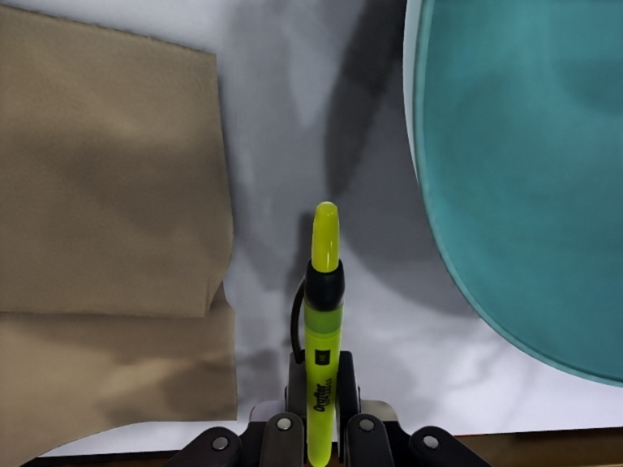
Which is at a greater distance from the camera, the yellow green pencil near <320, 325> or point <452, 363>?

Between the yellow green pencil near <320, 325> and point <452, 363>, the greater distance from the camera belongs to point <452, 363>.

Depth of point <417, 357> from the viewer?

From where the picture was taken, point <417, 357> is about 20 centimetres away.

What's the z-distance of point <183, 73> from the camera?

The camera is separated from point <183, 73> by 11 centimetres.

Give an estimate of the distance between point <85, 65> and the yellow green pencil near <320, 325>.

The distance of point <85, 65> from the yellow green pencil near <320, 325> is about 10 centimetres.

